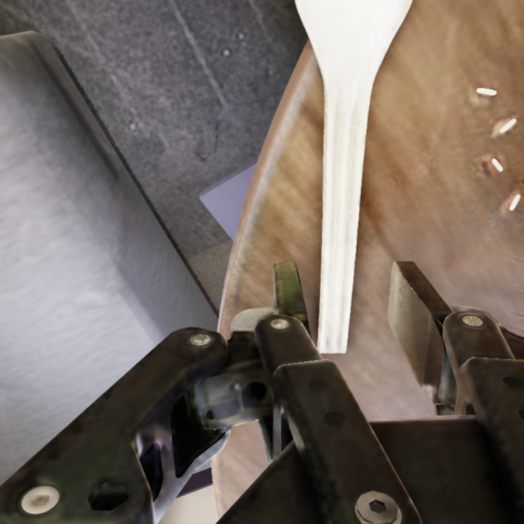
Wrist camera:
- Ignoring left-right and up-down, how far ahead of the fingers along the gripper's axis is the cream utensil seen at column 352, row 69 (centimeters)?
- Something like 1.0 cm.
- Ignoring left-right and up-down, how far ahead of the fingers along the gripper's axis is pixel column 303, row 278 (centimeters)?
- Something like 2.3 cm.
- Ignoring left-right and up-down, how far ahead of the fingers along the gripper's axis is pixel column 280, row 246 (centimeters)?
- Something like 2.2 cm.
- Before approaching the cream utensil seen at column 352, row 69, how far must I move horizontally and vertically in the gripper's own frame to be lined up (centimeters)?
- The gripper should go 0.1 cm to the right and 6.5 cm up.
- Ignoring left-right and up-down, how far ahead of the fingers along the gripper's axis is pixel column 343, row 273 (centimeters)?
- Something like 1.7 cm.
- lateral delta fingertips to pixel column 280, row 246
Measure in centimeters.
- Maybe 1.9 cm to the left.
